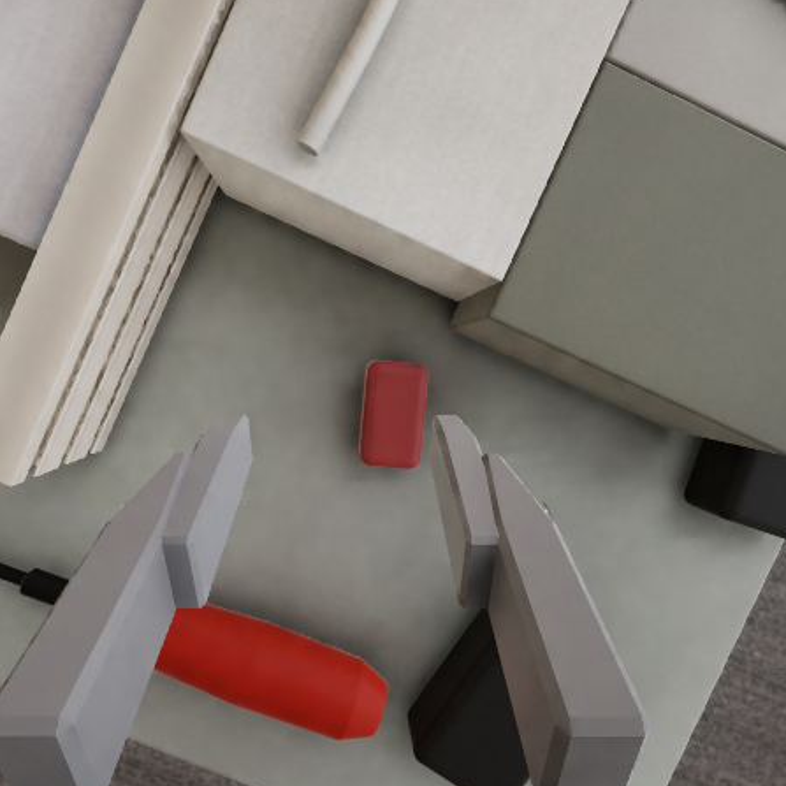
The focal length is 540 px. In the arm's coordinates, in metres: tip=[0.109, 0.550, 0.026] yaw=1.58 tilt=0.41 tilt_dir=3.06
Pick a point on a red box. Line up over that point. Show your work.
Red box: at (400, 401)
Going straight down, the gripper lands at: (341, 402)
Offset right in the image ~ 0.024 m
Offset up in the image ~ 0.003 m
Image right, in the arm's axes = (cos(yaw), sin(yaw)) = (cos(1.58), sin(1.58)) = (-0.009, 1.000)
Image up, in the arm's axes = (-sin(yaw), cos(yaw)) = (-1.000, -0.009)
Move = offset right * image right + offset up * image up = 0.024 * (-0.009, 1.000) + 0.003 * (-1.000, -0.009) = (-0.003, 0.024) m
Goal = tip + move = (0.109, 0.550) + (-0.003, 0.024) = (0.106, 0.574) m
Distance to move = sqrt((-0.003)**2 + 0.024**2) = 0.024 m
Already lined up (within 0.02 m)? 0.024 >= 0.02, so no
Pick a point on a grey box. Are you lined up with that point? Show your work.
Grey box: at (667, 255)
Going straight down, the gripper lands at: (341, 402)
Offset right in the image ~ 0.112 m
Offset up in the image ~ 0.056 m
Image right, in the arm's axes = (cos(yaw), sin(yaw)) = (cos(1.58), sin(1.58)) = (-0.009, 1.000)
Image up, in the arm's axes = (-sin(yaw), cos(yaw)) = (-1.000, -0.009)
Move = offset right * image right + offset up * image up = 0.112 * (-0.009, 1.000) + 0.056 * (-1.000, -0.009) = (-0.057, 0.111) m
Goal = tip + move = (0.109, 0.550) + (-0.057, 0.111) = (0.052, 0.661) m
Distance to move = sqrt((-0.057)**2 + 0.111**2) = 0.125 m
Lined up (within 0.02 m)? 0.125 >= 0.02, so no
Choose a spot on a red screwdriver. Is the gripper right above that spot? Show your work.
Red screwdriver: at (287, 688)
Going straight down, the gripper lands at: (341, 402)
Offset right in the image ~ -0.023 m
Offset up in the image ~ -0.115 m
Image right, in the arm's axes = (cos(yaw), sin(yaw)) = (cos(1.58), sin(1.58)) = (-0.009, 1.000)
Image up, in the arm's axes = (-sin(yaw), cos(yaw)) = (-1.000, -0.009)
Move = offset right * image right + offset up * image up = -0.023 * (-0.009, 1.000) + (-0.115) * (-1.000, -0.009) = (0.115, -0.022) m
Goal = tip + move = (0.109, 0.550) + (0.115, -0.022) = (0.224, 0.528) m
Distance to move = sqrt(0.115**2 + (-0.022)**2) = 0.117 m
Lined up (within 0.02 m)? 0.117 >= 0.02, so no
